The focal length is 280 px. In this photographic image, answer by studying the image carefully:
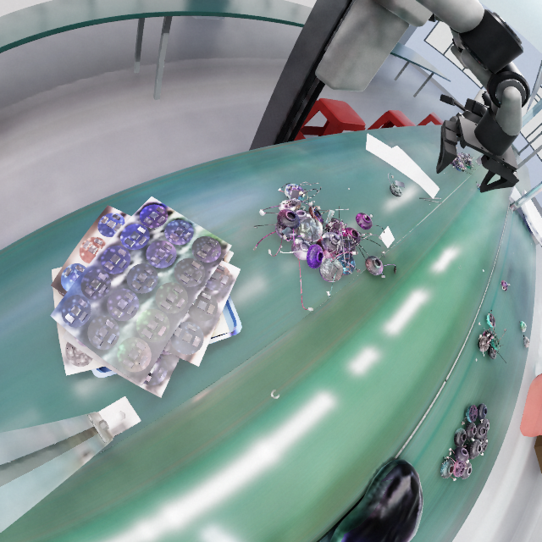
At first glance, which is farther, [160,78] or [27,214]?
[160,78]

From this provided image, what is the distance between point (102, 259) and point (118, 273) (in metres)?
0.032

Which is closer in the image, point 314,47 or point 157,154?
point 314,47

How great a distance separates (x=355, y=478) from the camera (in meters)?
0.341

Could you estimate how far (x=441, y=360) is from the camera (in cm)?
50.2

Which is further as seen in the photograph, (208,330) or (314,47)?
(314,47)

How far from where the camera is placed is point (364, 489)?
0.336 m

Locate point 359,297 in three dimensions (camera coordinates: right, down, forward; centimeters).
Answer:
(16.4, 4.9, 49.1)

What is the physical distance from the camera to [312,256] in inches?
18.02

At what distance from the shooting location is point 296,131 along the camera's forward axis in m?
0.913

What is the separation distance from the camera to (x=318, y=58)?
62.2 centimetres

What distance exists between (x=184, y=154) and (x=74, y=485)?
63.16 inches

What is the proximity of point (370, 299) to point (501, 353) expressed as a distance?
55.8 cm

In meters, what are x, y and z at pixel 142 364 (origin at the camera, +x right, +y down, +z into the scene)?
(-0.146, 0.106, 0.278)

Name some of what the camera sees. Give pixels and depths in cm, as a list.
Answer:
- circuit panel [173, 268]: 34.2 cm

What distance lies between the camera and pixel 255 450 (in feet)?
1.057

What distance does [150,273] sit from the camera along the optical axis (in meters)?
0.327

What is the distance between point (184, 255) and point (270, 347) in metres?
0.181
